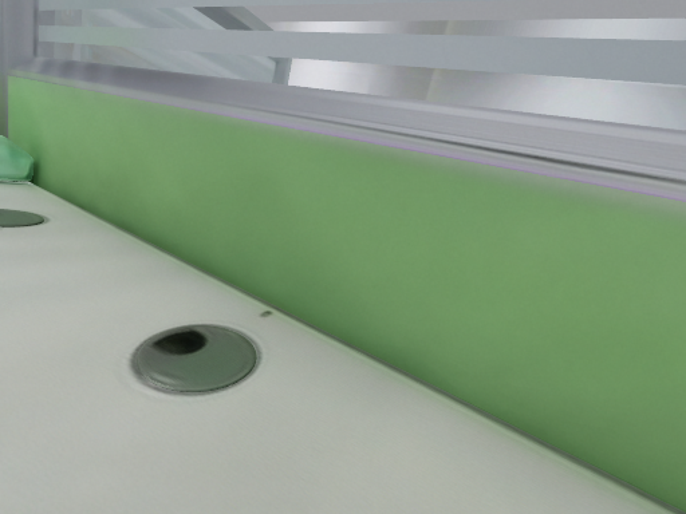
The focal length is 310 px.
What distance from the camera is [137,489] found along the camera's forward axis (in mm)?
109

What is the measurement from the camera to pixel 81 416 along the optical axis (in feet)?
0.42

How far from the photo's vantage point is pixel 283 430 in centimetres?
14.7

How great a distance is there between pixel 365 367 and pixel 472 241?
10.8 cm

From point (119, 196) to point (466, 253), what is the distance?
0.38 m

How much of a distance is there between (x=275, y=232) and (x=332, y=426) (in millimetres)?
157

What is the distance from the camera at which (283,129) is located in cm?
24.8

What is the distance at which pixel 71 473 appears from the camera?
109mm

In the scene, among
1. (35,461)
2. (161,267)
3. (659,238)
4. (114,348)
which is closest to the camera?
(35,461)

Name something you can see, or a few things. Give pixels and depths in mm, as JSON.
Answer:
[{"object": "oval disc", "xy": [212, 364], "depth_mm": 176}]

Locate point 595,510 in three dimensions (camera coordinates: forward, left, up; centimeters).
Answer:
(14.6, -11.7, -11.8)

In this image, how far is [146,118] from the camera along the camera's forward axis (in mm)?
326

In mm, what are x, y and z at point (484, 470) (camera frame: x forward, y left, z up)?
(153, -69, -104)

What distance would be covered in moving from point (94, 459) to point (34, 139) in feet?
1.78

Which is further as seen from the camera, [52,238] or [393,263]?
[52,238]

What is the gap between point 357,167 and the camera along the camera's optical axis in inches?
8.73

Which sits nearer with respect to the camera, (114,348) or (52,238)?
(114,348)

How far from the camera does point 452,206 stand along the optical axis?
195 millimetres
